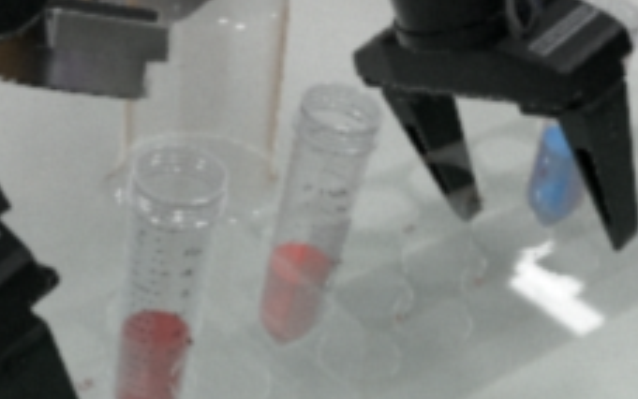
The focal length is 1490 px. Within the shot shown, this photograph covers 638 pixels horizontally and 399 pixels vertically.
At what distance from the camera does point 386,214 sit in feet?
2.275

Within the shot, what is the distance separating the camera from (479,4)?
0.549m

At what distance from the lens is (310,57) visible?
0.813 meters

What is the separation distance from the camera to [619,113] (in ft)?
1.835

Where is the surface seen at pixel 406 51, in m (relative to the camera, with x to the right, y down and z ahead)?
(0.034, -0.058, 0.584)

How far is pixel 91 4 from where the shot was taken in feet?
1.416

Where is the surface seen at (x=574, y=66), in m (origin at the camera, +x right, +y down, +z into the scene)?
(0.092, -0.048, 0.534)

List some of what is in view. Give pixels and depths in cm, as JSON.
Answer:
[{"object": "test tube", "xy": [167, 189], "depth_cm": 47.9}]

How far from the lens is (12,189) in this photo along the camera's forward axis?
0.681 metres

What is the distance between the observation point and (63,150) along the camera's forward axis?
28.05 inches

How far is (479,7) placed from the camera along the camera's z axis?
1.803ft
